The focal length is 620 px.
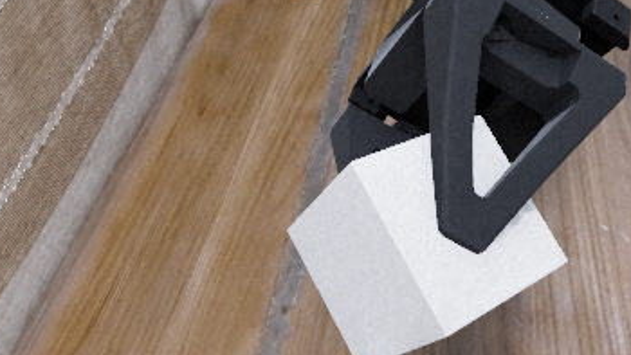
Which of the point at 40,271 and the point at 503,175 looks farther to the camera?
the point at 40,271

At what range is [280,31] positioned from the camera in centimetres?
82.4

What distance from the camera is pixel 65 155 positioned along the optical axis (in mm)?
669

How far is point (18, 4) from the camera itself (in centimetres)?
64.1

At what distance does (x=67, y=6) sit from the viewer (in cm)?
70.1

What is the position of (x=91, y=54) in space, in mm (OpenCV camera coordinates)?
(-250, -136, 724)

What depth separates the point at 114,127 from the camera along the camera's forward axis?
0.743 meters

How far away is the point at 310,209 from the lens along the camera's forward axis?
0.639 ft

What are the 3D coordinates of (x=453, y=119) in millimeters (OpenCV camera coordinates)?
(40, -16, 178)

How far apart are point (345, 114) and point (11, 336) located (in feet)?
1.546

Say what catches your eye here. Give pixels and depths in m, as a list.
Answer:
- small white box [365, 245]: 0.176 m

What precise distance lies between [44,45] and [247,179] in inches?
9.91

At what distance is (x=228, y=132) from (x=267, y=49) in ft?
0.505

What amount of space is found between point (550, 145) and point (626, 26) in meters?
0.055

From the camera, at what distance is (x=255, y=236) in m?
0.566

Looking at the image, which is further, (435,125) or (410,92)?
(410,92)

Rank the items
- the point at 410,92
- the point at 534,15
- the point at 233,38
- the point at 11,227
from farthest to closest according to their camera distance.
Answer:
the point at 233,38 → the point at 11,227 → the point at 410,92 → the point at 534,15

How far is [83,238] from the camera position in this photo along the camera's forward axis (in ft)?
2.174
